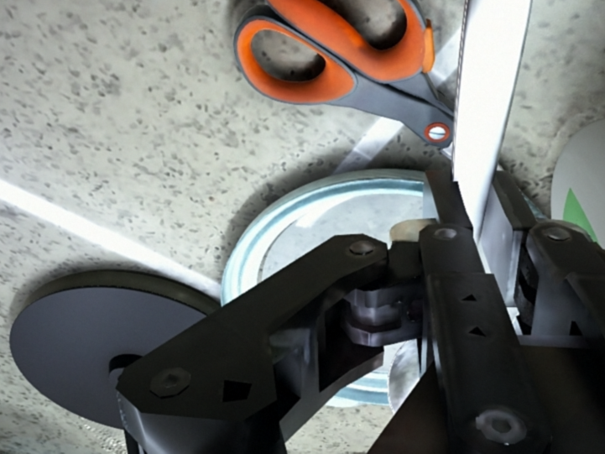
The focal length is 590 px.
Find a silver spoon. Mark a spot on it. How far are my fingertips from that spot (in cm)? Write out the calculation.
Where the fingertips would meet: at (463, 202), depth ≈ 17.0 cm
Silver spoon: at (479, 85), depth ≈ 13.7 cm
Ahead = object depth - fingertip depth = 13.7 - 17.0 = -3.3 cm
Right of the fingertips ≈ -0.2 cm
Down from the fingertips ≈ -2.8 cm
Distance = sqrt(ahead^2 + right^2 + down^2) = sqrt((-3.3)^2 + (-0.2)^2 + (-2.8)^2) = 4.3 cm
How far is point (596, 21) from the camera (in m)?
0.240
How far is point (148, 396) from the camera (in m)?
0.081
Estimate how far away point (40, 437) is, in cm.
45.7
